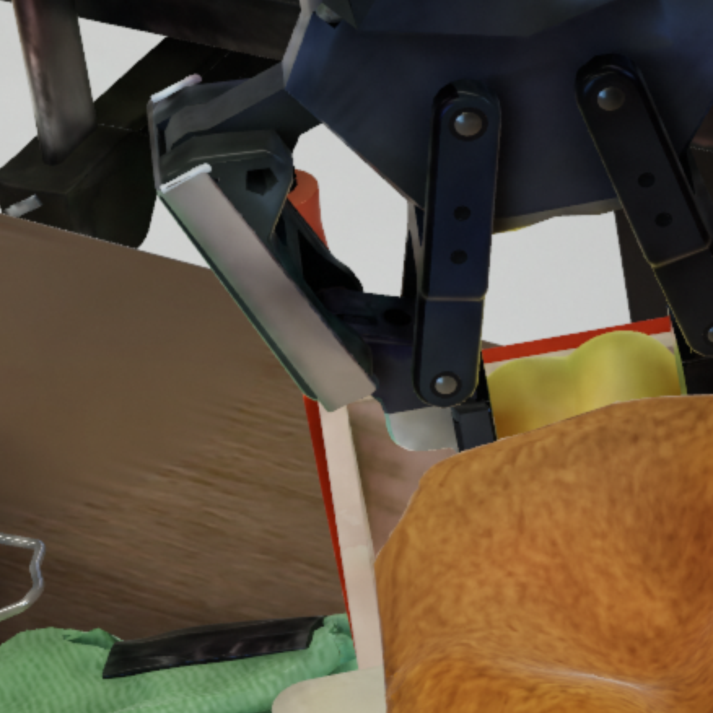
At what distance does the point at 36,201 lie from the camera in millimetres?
1432

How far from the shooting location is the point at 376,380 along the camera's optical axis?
41.84 inches

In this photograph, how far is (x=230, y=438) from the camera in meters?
1.31

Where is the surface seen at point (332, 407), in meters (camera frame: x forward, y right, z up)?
(1.062, -0.004, -0.009)

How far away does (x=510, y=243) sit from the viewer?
8.772ft

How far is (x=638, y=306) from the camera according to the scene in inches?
59.11

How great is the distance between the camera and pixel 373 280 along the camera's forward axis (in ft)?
8.74

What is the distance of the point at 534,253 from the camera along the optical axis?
104.88 inches

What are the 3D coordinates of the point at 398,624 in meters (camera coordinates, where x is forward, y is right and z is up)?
(0.974, 0.007, -0.045)

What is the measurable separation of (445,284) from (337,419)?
0.11 metres

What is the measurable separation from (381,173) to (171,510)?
10.33 inches

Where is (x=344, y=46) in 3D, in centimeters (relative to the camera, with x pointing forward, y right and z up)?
(102.5, -0.2, 5.4)

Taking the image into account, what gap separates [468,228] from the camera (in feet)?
3.41

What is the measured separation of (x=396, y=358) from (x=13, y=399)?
28.7cm

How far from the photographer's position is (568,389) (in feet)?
3.59
